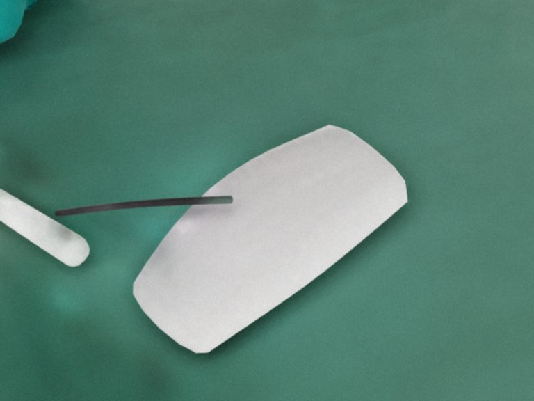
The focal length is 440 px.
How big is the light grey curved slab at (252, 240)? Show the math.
Real size ≈ 14.9 cm
Edge pixels: (150, 319), (373, 148)
Apparent size = √((373 − 150)² + (319 − 148)²) = 281 px
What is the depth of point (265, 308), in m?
0.208
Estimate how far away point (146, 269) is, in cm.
21.5
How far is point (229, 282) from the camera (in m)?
0.205
